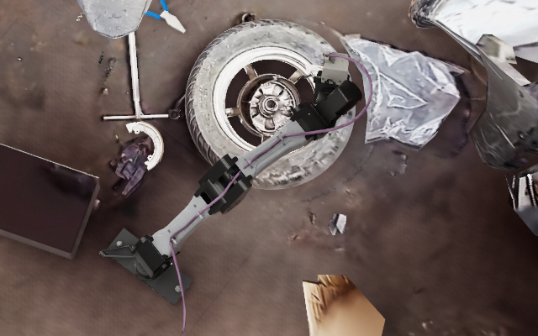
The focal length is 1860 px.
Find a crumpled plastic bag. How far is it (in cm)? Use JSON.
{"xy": [422, 86], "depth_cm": 450.5}
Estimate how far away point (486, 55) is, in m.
4.034
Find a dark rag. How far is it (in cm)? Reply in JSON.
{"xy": [129, 161], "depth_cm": 444.9}
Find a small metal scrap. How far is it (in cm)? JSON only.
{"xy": [336, 227], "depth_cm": 444.2}
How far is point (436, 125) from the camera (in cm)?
445.6
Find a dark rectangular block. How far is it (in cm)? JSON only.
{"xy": [52, 196], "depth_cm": 432.8}
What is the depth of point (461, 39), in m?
4.102
